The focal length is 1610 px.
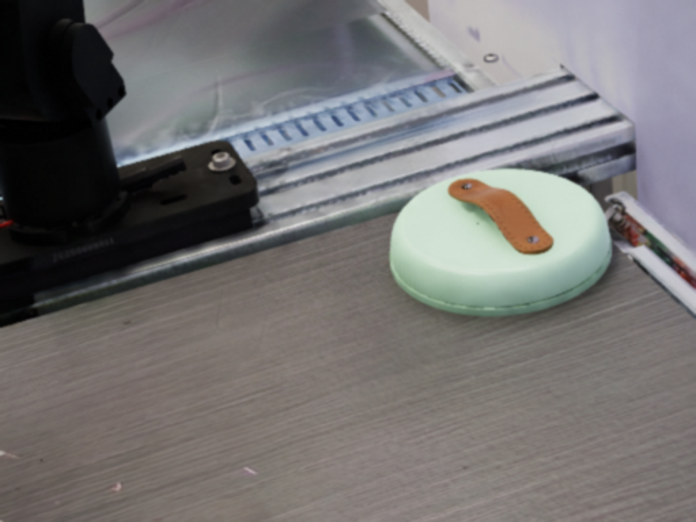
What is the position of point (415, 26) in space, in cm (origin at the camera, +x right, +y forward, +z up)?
(4.5, 107.8, 15.7)

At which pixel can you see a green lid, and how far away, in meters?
[457,260], 0.780 meters

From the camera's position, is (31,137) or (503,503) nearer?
(503,503)

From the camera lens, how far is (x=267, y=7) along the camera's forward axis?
1127 millimetres

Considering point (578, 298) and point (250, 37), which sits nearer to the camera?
point (578, 298)

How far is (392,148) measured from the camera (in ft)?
3.056

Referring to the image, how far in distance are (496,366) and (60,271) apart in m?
0.246

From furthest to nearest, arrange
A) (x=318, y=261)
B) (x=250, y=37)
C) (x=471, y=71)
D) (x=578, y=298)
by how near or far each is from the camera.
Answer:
1. (x=250, y=37)
2. (x=471, y=71)
3. (x=318, y=261)
4. (x=578, y=298)

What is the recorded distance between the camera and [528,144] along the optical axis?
3.047ft

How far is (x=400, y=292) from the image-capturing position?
80.1cm

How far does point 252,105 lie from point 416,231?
23.1 cm

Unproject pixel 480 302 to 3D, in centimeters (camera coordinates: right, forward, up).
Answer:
(6.3, 77.2, -2.0)

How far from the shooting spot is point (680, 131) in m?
0.865

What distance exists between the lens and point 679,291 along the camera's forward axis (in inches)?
31.24

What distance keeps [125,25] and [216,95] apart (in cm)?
14.7

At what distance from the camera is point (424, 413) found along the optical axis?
716 millimetres

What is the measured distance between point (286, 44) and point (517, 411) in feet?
1.423

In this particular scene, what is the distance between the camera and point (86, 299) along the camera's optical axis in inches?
33.30
